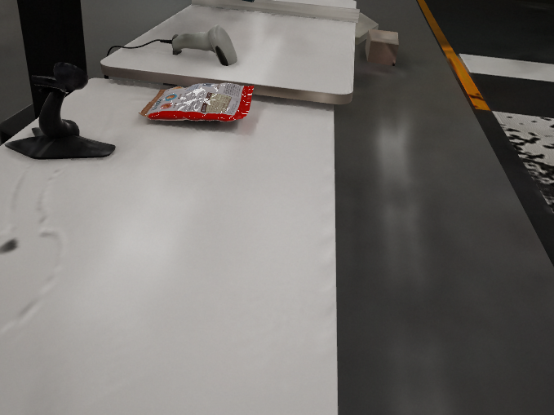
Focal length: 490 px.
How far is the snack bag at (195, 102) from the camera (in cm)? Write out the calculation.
Physical size ≈ 21.7 cm
Edge pixels: (148, 102), (250, 102)
Size in pixels = 250 - 148 = 102 px
Depth = focal length * physical size / size in pixels = 490 * 21.7 / 102 = 104.2 cm
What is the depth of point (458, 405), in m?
1.30
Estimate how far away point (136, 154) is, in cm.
87.0
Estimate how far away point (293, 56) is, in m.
1.32
